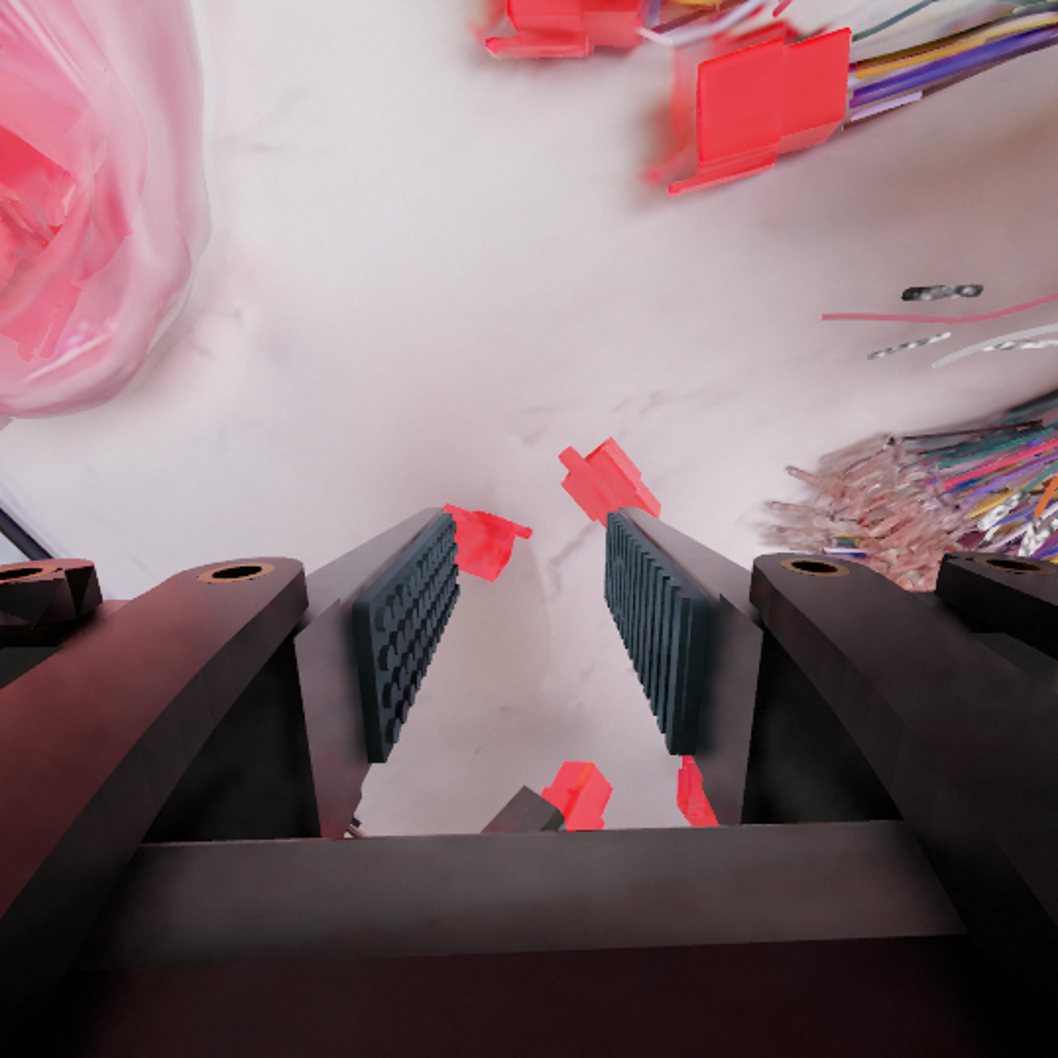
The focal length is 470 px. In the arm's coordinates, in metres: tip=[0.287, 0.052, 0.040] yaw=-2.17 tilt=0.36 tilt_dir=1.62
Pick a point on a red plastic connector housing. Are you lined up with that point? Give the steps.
Red plastic connector housing: pixel (598, 478)
Going straight down, the gripper lands at: (578, 484)
Gap right in the picture ≈ 0.010 m
Gap up in the picture ≈ 0.009 m
Picture right, in the arm's axes = (cos(yaw), sin(yaw)) = (cos(-2.17), sin(-2.17)) = (-0.564, -0.826)
Picture up, in the arm's axes = (-sin(yaw), cos(yaw)) = (0.826, -0.564)
Move = gap right × picture right + gap up × picture up = 0.010 × (-0.564, -0.826) + 0.009 × (0.826, -0.564) = (0.002, -0.013) m
Goal = tip + move = (0.287, 0.052) + (0.002, -0.013) = (0.289, 0.039) m
Length of the move = √(0.002² + (-0.013)²) = 0.013 m
Lined up (within 0.02 m)? 0.013 < 0.02, so yes
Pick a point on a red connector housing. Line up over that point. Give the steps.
Red connector housing: pixel (756, 107)
Going straight down, the gripper lands at: (578, 484)
Gap right in the picture ≈ 0.038 m
Gap up in the picture ≈ 0.091 m
Picture right, in the arm's axes = (cos(yaw), sin(yaw)) = (cos(-2.17), sin(-2.17)) = (-0.564, -0.826)
Picture up, in the arm's axes = (-sin(yaw), cos(yaw)) = (0.826, -0.564)
Move = gap right × picture right + gap up × picture up = 0.038 × (-0.564, -0.826) + 0.091 × (0.826, -0.564) = (0.054, -0.083) m
Goal = tip + move = (0.287, 0.052) + (0.054, -0.083) = (0.341, -0.031) m
Length of the move = √(0.054² + (-0.083)²) = 0.099 m
Lined up to begin with (within 0.02 m)? 0.099 ≥ 0.02, so no
